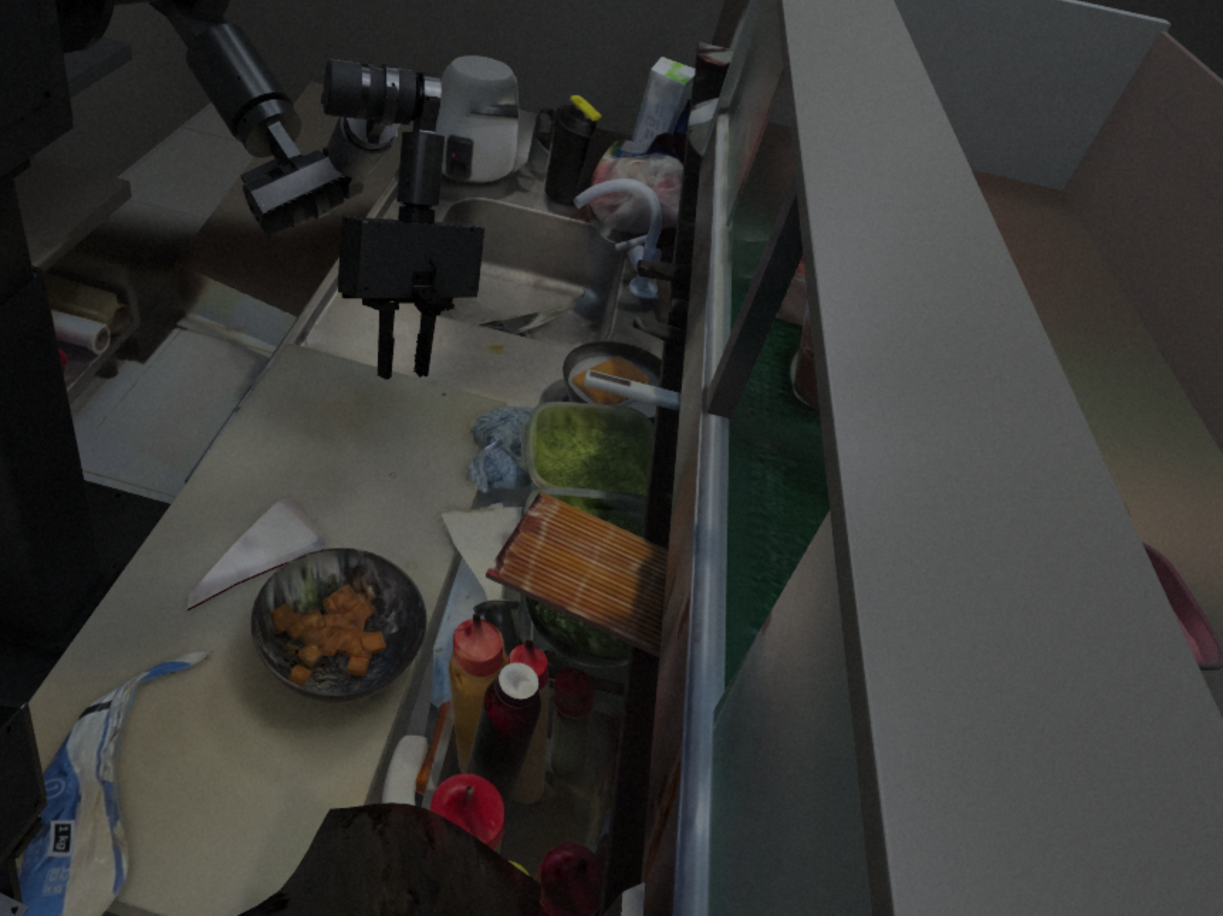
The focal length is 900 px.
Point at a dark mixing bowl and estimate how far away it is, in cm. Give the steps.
Location: (313, 578)
Opposite edges: (251, 625), (426, 625)
Apparent size = 426 − 251 = 175 px
True size ≈ 17.2 cm
Depth = focal length × true size ÷ apparent size = 900 × 17.2 ÷ 175 = 88.5 cm
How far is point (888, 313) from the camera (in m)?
0.513
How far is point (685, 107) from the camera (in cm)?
184.2
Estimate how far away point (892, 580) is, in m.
0.358
